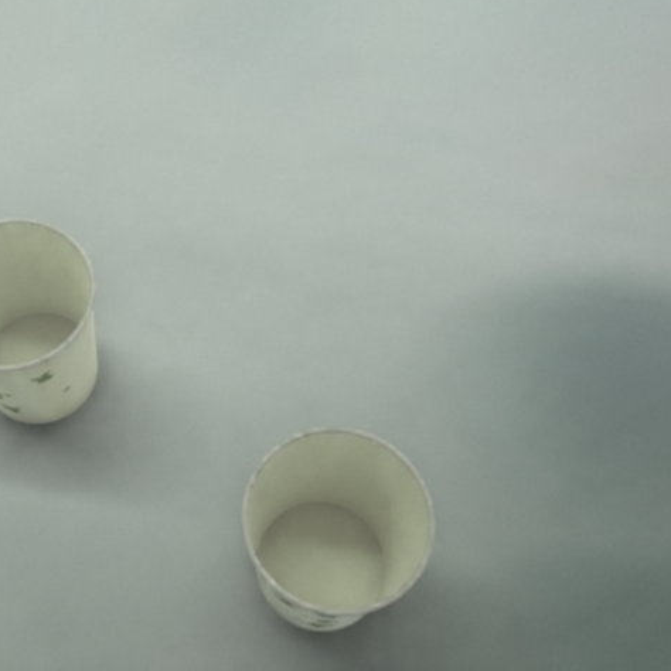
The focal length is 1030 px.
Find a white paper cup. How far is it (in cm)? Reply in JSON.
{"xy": [364, 523], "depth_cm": 47.9}
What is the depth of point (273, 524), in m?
0.479
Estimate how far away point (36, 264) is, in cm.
49.2
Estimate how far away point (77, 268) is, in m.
0.472
